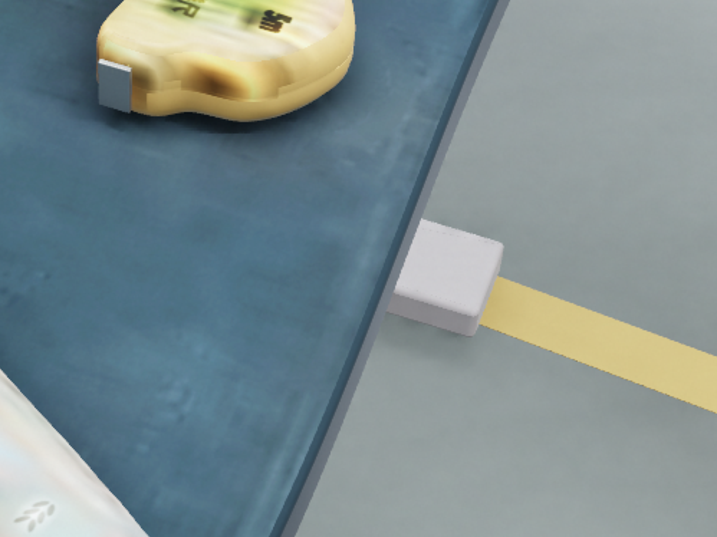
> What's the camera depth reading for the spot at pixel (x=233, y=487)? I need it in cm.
73.6
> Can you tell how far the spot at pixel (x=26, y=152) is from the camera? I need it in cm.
81.3
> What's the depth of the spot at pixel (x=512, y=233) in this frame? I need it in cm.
179.3
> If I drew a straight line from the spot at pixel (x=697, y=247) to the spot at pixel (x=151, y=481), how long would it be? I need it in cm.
110.7
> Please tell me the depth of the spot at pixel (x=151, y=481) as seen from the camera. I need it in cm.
73.6
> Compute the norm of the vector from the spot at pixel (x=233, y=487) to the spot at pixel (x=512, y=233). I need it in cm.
107.1
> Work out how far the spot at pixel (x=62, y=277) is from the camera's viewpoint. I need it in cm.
78.1
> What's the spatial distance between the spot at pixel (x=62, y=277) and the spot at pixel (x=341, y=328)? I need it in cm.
8.8
